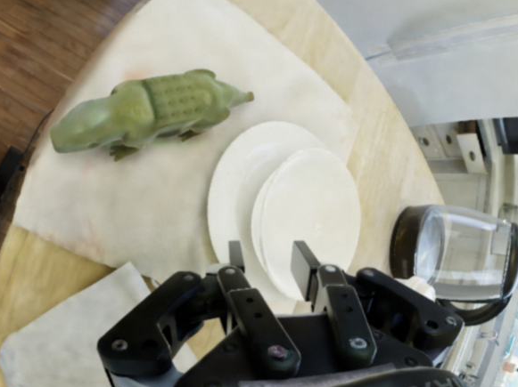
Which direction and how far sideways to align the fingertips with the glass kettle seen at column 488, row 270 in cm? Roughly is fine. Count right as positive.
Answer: 32
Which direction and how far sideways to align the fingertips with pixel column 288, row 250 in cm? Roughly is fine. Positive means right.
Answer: 4
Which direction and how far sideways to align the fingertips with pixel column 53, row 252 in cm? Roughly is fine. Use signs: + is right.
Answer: -15
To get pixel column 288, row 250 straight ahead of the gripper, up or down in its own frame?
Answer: down
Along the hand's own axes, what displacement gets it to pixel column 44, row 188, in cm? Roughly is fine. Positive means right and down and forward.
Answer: -15, -4, 2
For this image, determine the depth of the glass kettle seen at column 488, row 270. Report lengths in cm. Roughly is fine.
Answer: 27
